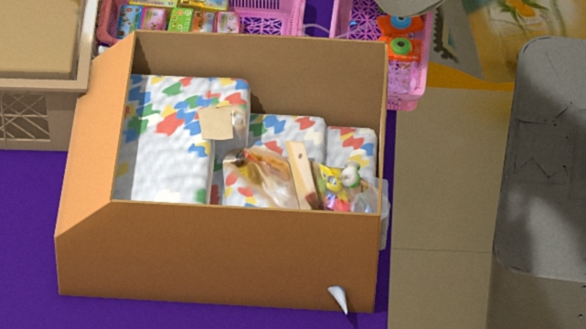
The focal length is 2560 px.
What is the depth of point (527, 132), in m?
3.84
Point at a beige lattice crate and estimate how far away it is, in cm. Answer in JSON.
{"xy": [60, 97], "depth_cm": 332.1}
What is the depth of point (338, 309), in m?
3.17
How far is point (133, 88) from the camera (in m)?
3.31
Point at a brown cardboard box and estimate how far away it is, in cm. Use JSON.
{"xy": [293, 254], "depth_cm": 311.2}
